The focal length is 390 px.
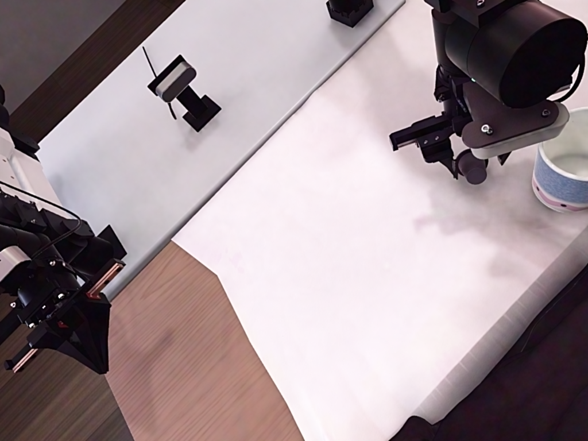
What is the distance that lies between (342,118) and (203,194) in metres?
0.247

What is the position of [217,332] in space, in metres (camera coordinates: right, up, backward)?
(-0.103, -0.152, -0.527)

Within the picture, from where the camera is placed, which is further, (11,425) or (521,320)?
(11,425)

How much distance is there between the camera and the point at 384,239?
48.9 cm

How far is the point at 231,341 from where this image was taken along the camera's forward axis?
1.688ft

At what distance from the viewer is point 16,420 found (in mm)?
1533

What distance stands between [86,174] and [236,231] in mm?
371

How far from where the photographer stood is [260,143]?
622 millimetres

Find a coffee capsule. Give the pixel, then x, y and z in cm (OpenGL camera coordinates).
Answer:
(478, 172), at (20.7, 5.4, -43.6)

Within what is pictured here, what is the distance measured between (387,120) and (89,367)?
1.593ft

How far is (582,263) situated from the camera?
394 mm

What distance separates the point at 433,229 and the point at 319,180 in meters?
0.174

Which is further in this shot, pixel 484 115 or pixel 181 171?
pixel 181 171

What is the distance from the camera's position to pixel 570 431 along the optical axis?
0.227 metres

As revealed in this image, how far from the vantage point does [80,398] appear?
1463mm

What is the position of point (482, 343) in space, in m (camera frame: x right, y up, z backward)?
(0.185, -0.120, -0.381)

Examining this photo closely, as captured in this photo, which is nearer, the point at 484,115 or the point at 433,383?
the point at 484,115

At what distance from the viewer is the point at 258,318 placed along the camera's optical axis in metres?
0.510
